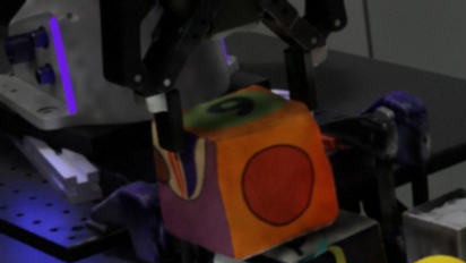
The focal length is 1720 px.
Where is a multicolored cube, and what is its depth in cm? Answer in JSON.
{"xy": [238, 192], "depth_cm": 98.1}
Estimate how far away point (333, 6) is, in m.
1.016
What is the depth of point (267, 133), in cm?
98.8
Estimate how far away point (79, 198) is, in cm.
127.3
